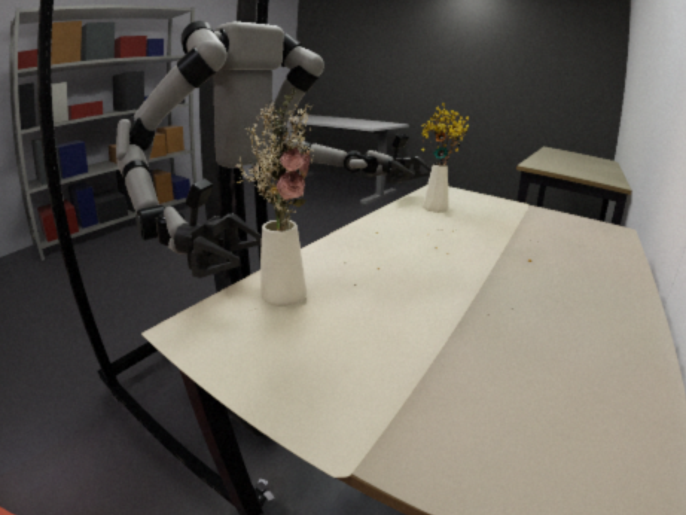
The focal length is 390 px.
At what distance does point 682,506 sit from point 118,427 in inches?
64.03

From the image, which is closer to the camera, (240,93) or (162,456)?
(240,93)

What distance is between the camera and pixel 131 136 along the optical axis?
791mm

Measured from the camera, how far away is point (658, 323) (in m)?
0.538

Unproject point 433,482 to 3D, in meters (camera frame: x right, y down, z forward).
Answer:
(0.084, 0.228, 0.335)

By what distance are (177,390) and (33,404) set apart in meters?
0.715

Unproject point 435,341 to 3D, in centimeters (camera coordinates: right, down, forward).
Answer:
(13.4, 12.5, 54.8)

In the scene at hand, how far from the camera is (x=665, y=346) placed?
0.479 metres

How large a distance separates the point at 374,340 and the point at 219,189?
833 millimetres

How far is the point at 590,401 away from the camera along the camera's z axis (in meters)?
0.407

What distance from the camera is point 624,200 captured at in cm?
160.4

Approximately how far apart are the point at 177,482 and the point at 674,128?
1.984m

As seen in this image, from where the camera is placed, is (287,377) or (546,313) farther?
(546,313)

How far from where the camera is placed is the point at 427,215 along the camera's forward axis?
1063 mm

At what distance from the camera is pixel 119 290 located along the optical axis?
2134 millimetres

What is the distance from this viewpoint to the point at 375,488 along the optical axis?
334 mm

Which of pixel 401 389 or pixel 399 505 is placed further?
pixel 401 389
